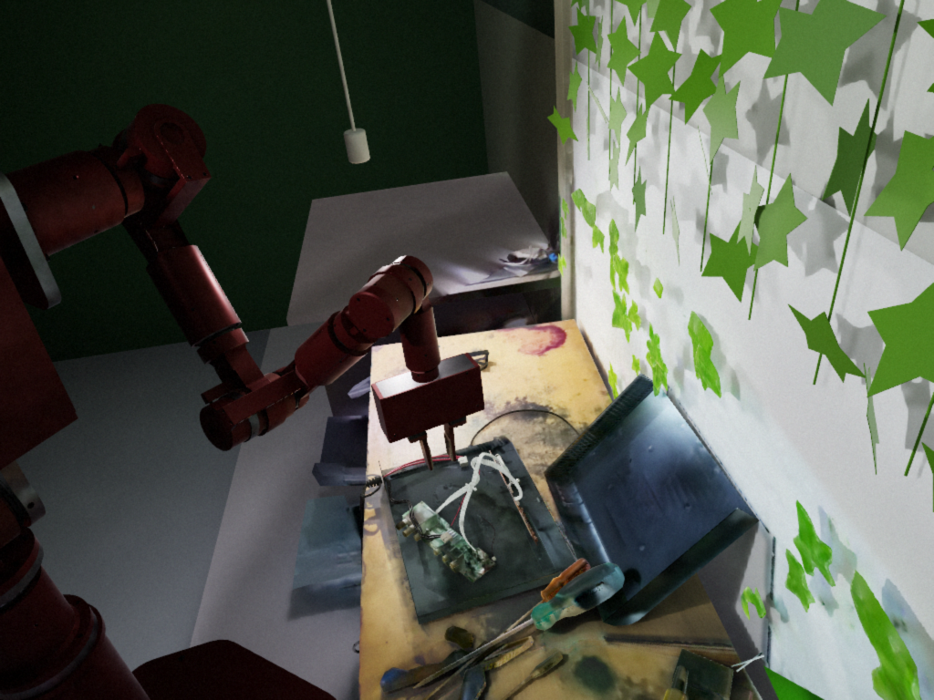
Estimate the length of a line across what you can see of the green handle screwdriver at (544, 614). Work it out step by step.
Physical size ≈ 26.8 cm
Edges: (418, 687), (621, 570)
Apparent size = √((621 − 418)² + (687 − 570)²) = 234 px
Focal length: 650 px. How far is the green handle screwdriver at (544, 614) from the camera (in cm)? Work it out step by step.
Distance from the camera = focal length × physical size ÷ apparent size = 650 × 26.8 ÷ 234 = 74.4 cm
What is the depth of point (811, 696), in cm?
42.0
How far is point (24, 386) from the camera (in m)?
0.684
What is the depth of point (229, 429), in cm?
82.5
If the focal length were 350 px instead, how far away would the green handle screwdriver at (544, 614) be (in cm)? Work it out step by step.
Distance from the camera = focal length × physical size ÷ apparent size = 350 × 26.8 ÷ 234 = 40.1 cm
